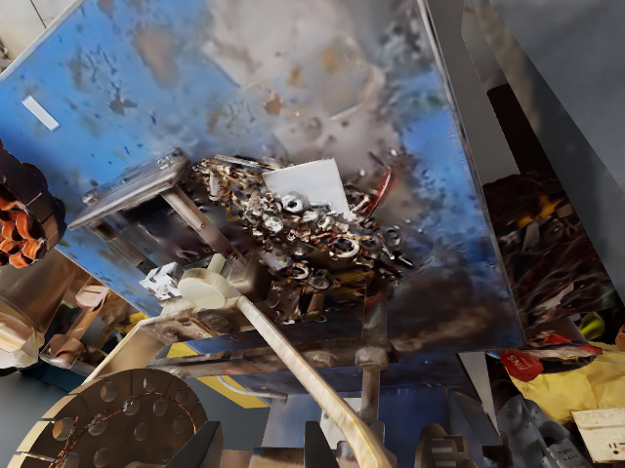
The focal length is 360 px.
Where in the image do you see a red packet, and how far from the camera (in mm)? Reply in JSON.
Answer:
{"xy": [517, 363], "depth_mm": 640}

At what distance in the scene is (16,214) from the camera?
0.247m

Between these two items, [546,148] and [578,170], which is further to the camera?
[546,148]

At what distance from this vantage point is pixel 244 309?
0.773ft

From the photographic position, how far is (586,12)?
0.370 m

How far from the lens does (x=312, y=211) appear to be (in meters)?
0.232

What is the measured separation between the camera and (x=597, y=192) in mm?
270

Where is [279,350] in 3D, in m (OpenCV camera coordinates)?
(-0.018, 0.064, 0.195)

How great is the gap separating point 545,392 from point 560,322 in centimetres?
62.3

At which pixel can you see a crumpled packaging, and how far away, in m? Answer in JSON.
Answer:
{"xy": [542, 343], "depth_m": 0.588}

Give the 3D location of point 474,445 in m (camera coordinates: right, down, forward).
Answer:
(0.212, 0.277, 0.466)

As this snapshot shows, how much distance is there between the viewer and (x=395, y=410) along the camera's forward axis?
0.415 meters

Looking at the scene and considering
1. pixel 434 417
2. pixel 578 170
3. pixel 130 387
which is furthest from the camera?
pixel 434 417

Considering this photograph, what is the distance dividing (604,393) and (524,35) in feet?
3.481

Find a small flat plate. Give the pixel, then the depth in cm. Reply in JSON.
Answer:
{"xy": [324, 193], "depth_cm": 22.0}

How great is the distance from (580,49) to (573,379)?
1.054 metres

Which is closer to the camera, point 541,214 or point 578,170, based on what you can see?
point 578,170

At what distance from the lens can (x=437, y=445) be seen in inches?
4.76

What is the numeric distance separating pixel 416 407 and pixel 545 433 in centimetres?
100.0

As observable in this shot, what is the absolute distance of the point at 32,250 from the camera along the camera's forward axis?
266mm
